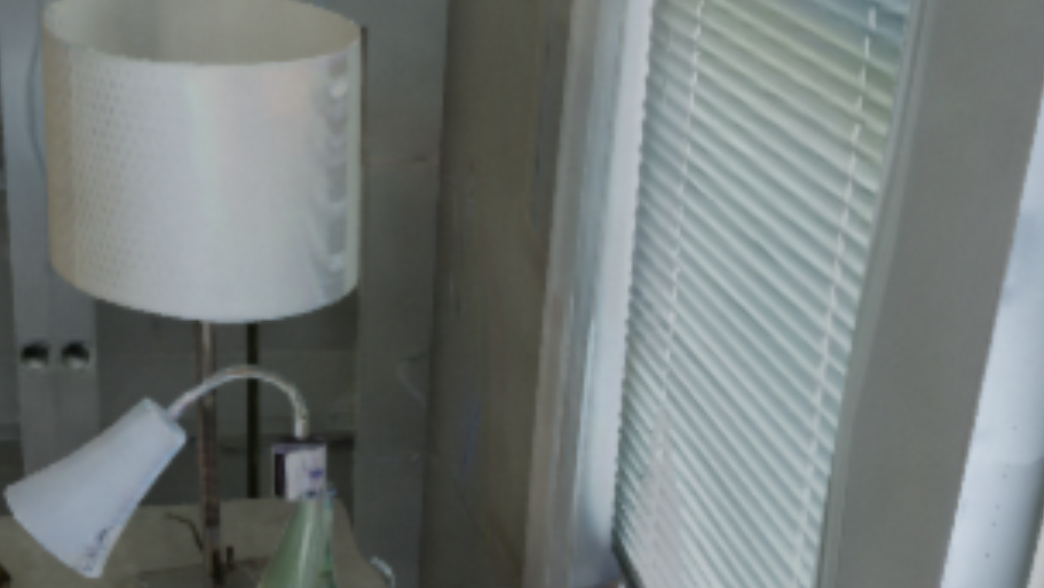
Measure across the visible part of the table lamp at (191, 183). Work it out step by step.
Actual size ≈ 28.2 cm
Edges: (48, 183), (360, 183)
Size in pixels = 360 - 48 = 312 px
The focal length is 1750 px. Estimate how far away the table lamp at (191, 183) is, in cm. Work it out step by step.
Distance = focal length · actual size / size in pixels = 1750 · 28.2 / 312 = 158.2 cm
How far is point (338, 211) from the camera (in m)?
1.56
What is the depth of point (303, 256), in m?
1.55
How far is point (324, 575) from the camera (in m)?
1.65
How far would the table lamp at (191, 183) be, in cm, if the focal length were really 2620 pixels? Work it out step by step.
Distance = focal length · actual size / size in pixels = 2620 · 28.2 / 312 = 236.8 cm
